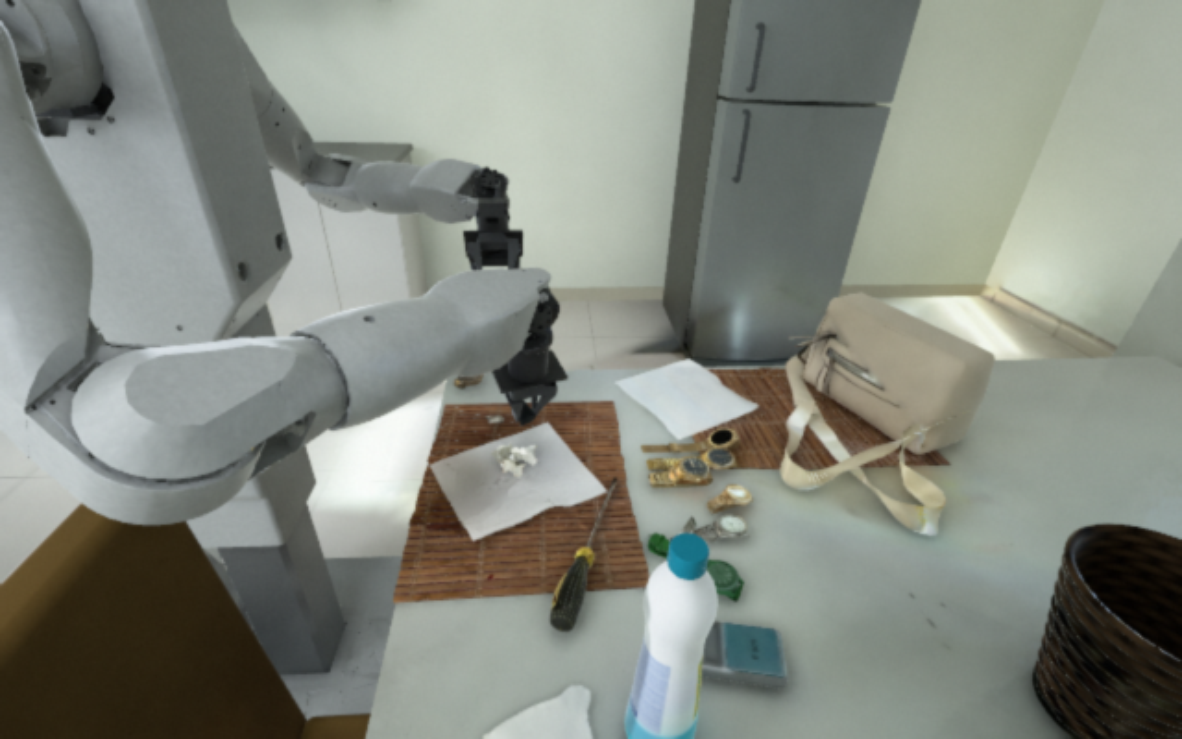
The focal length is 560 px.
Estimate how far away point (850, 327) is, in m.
1.01
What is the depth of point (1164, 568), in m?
0.56
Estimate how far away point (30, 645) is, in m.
0.44
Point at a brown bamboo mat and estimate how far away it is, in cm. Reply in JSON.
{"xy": [453, 560], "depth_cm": 71.8}
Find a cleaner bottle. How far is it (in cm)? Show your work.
Location: (676, 658)
Edges: (640, 649), (701, 659)
Size in pixels = sqrt((701 - 640)**2 + (659 - 649)**2) = 62 px
True size ~ 5.0 cm
Distance from the camera = focal length * true size / size in pixels = 560 * 5.0 / 62 = 45.2 cm
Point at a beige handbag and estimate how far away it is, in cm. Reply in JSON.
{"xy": [885, 364], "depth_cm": 94.4}
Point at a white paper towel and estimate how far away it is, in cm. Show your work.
Location: (501, 497)
Edges: (450, 502), (576, 458)
Size in pixels = sqrt((576 - 450)**2 + (502 - 458)**2) = 133 px
True size ~ 20.7 cm
Distance from the camera = focal length * true size / size in pixels = 560 * 20.7 / 133 = 87.2 cm
